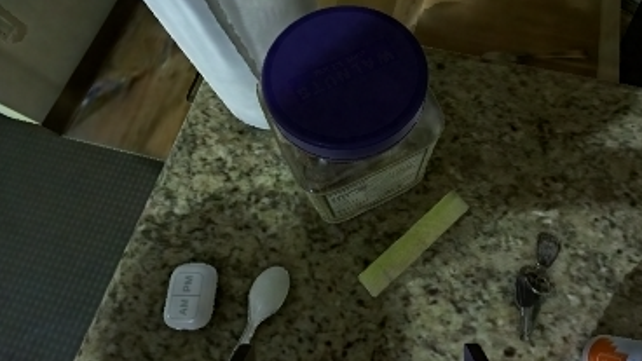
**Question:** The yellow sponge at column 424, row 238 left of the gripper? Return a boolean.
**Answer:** false

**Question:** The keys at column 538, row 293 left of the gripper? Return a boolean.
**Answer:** false

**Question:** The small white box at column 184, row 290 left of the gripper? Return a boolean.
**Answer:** true

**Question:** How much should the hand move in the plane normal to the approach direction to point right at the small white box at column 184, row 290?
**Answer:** It's 17.0 cm to the left and 4.0 cm down in the gripper's frame.

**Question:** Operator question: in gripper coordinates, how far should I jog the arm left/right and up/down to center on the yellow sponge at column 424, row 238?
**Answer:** To center the yellow sponge at column 424, row 238 on the tool axis, the gripper moves 5.4 cm to the right and 1.8 cm up.

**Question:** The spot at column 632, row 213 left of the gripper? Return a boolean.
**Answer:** false

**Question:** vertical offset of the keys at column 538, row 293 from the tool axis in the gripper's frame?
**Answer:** The up/down move of the end effector in its own frame that lines it up with the keys at column 538, row 293 is 4.3 cm down.

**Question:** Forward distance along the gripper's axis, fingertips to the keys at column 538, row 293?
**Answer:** 17.1 cm from the fingertips.

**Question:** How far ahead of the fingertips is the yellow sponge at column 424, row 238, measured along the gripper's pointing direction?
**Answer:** 14.2 cm.

